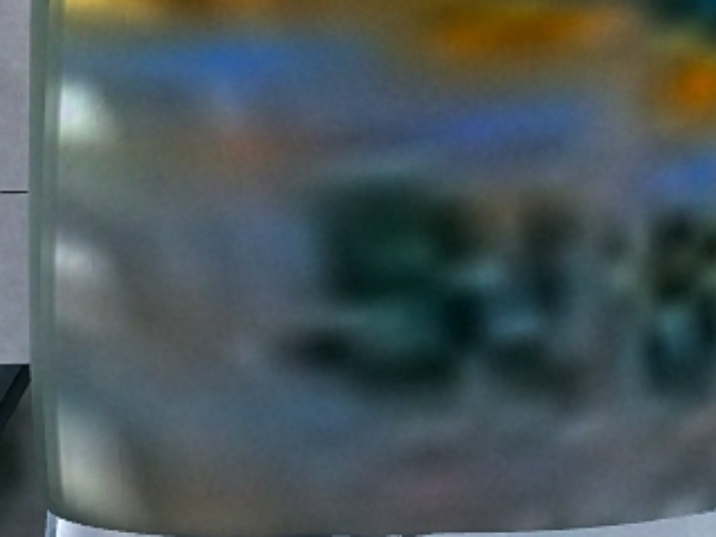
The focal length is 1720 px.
Tell me if the point at 647,151 is nearer to the camera than 29cm.
Yes
What depth does the camera see the point at 643,342 at?
~12.3cm
Would you say the point at 5,479 sits under 30cm away from the camera?
Yes
how far between the point at 5,479 and the point at 661,508
~5.3cm
Find the distance between the point at 230,46 and the camera.
~12.2cm
What's the distance from my viewpoint to the point at 661,508?
~12.4cm
